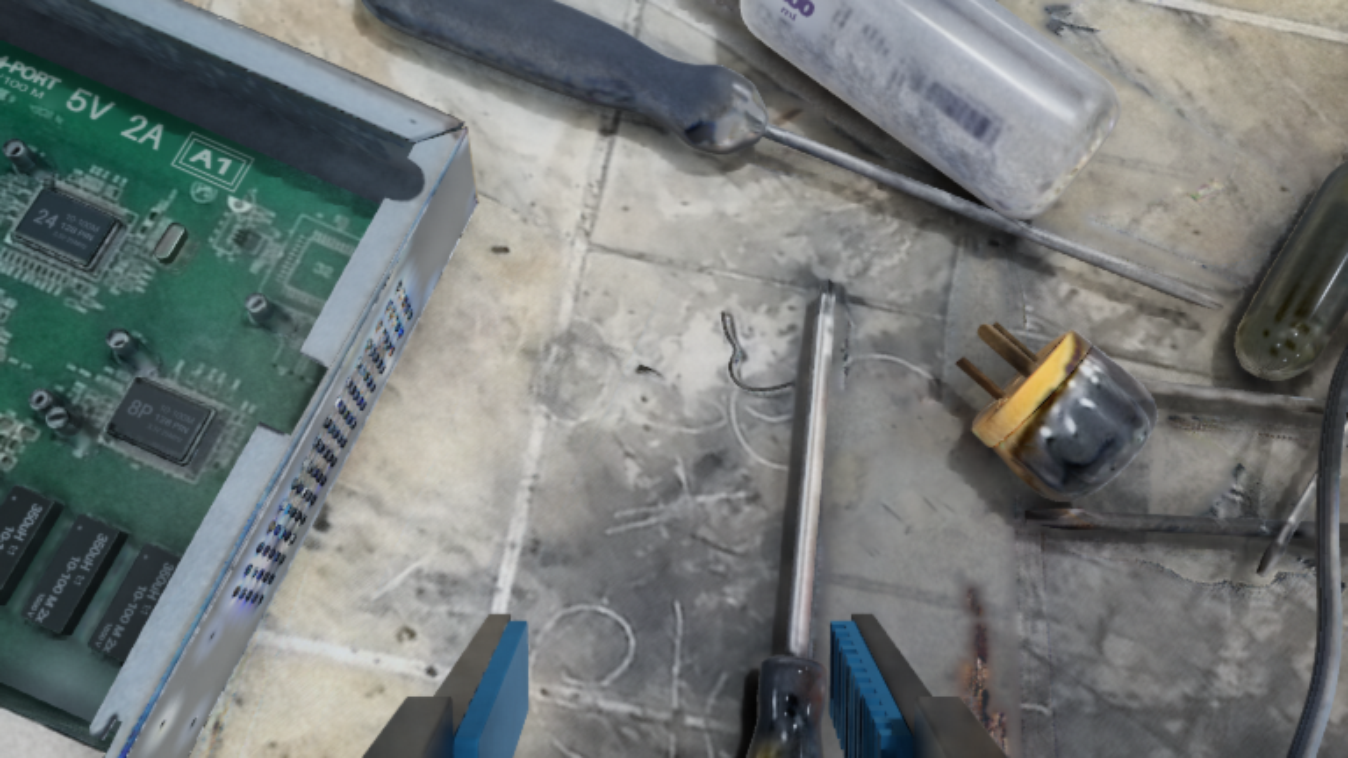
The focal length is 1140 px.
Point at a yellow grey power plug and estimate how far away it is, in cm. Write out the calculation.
Position in the image: (1089, 434)
Endpoints: (1002, 457), (1095, 346)
Size in pixels = √((1095 − 1002)² + (457 − 346)²) = 145 px
Actual size ≈ 3.5 cm
Distance from the camera = focal length × actual size ÷ size in pixels = 1140 × 3.5 ÷ 145 = 27.5 cm
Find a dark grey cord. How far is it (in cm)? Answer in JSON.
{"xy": [1322, 693], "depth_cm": 24.8}
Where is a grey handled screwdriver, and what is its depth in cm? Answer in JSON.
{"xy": [587, 53], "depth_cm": 29.9}
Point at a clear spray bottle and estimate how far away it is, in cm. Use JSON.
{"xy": [878, 62], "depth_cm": 29.2}
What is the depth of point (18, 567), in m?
0.26
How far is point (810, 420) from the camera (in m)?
0.29
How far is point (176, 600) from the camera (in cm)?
22.8
